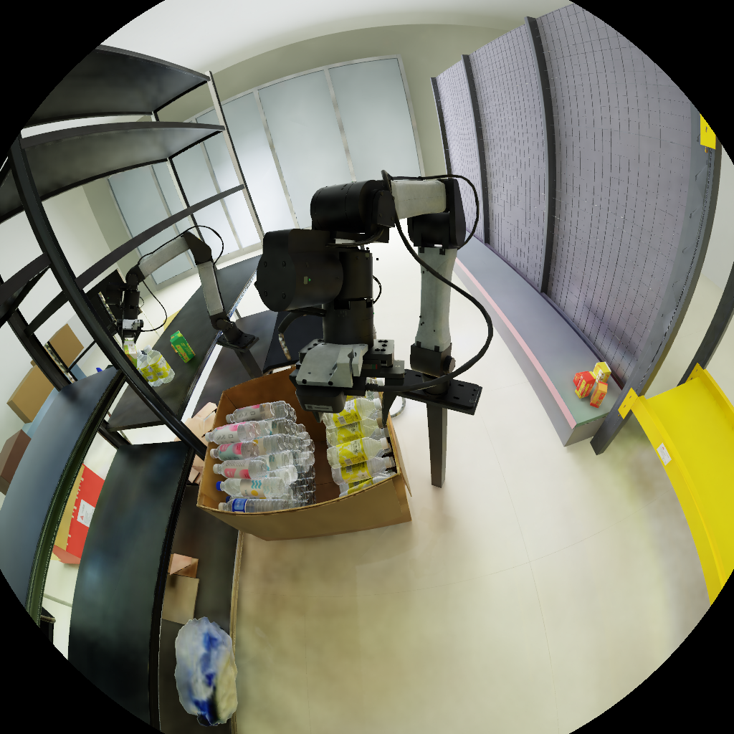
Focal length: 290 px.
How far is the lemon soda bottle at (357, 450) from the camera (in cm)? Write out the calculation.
Real size ≈ 15.1 cm
Edge pixels: (327, 459), (381, 444)
Size in pixels = √((381 - 327)² + (459 - 444)²) = 56 px
Depth = focal length × real size / size in pixels = 290 × 15.1 / 56 = 78.2 cm
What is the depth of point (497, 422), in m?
1.173
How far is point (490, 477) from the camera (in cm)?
100.3
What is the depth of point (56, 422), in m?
0.487
